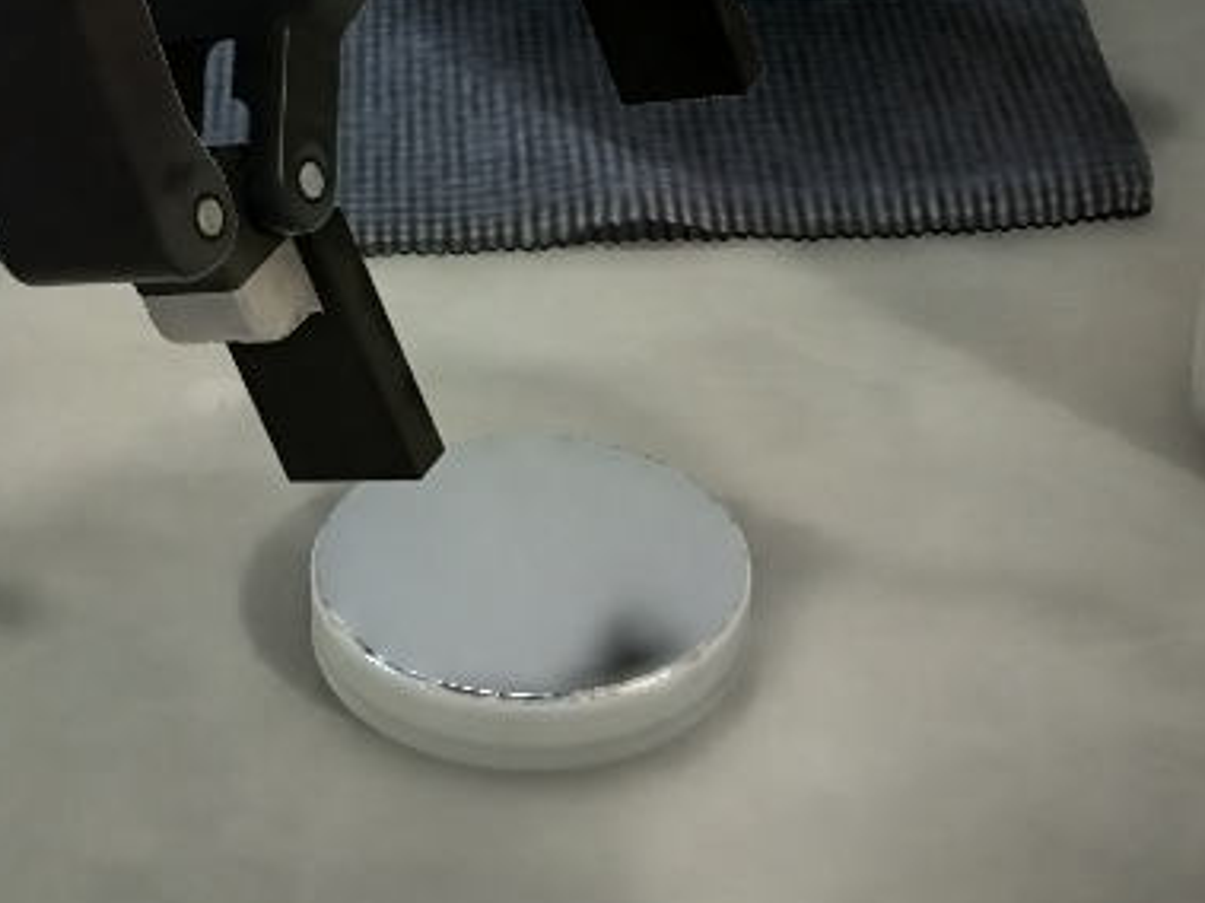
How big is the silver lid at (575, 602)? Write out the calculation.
Real size ≈ 6.2 cm
Edge pixels: (312, 602), (750, 602)
Size in the image = 750 - 312 = 438 px
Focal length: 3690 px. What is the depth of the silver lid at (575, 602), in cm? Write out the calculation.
Distance from the camera = focal length · real size / size in the image = 3690 · 6.2 / 438 = 52.2 cm
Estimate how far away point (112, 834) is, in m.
0.504
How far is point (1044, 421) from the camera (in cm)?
57.2
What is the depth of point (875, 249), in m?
0.613
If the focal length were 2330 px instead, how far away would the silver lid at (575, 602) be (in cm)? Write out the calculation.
Distance from the camera = focal length · real size / size in the image = 2330 · 6.2 / 438 = 33.0 cm
